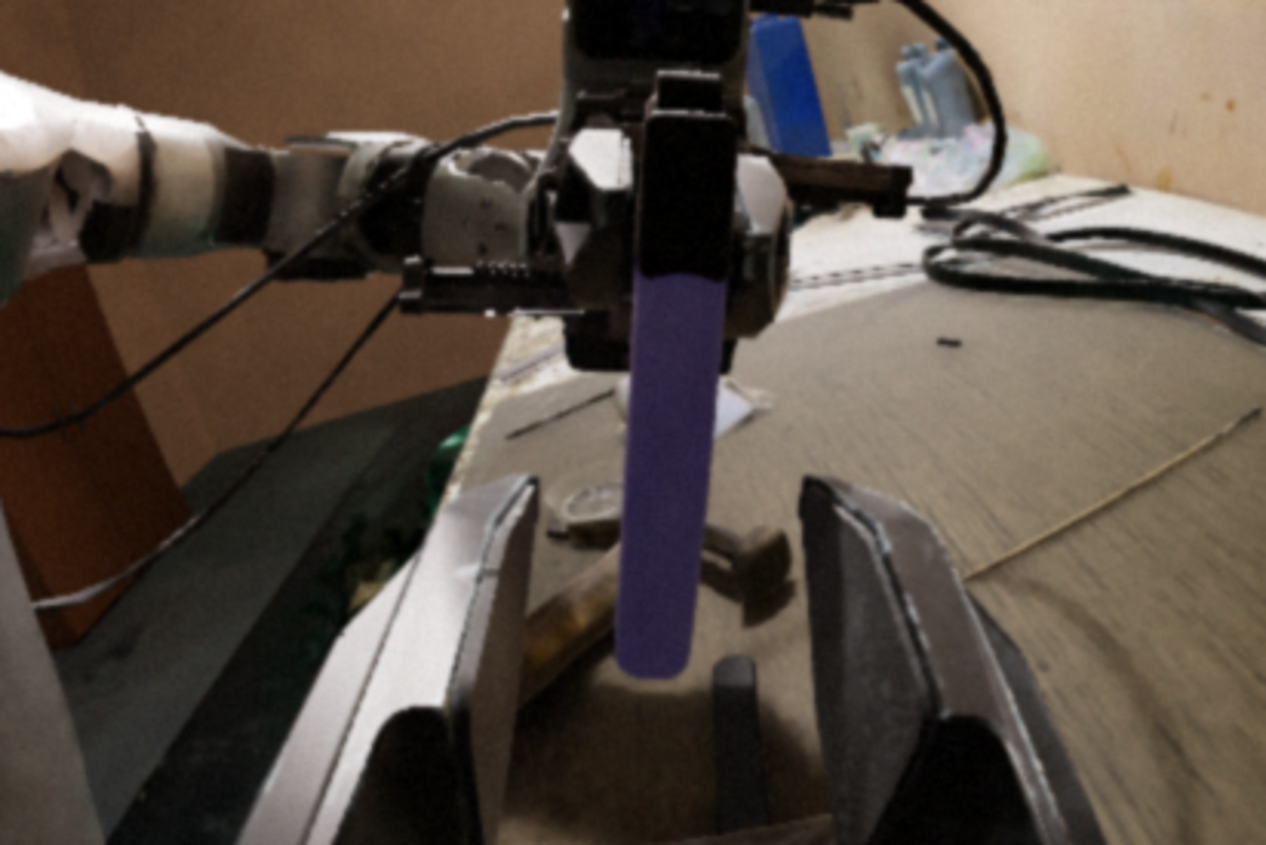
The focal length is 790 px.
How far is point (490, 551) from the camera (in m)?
0.07
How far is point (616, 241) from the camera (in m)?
0.10
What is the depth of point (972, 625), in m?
0.06
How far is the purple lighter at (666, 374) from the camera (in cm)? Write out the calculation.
Actual size ≈ 1.1 cm
Opposite edges: (630, 372), (718, 379)
Size in pixels = √((718 - 630)² + (379 - 372)²) = 88 px
Depth = focal length · actual size / size in pixels = 790 · 1.1 / 88 = 9.9 cm
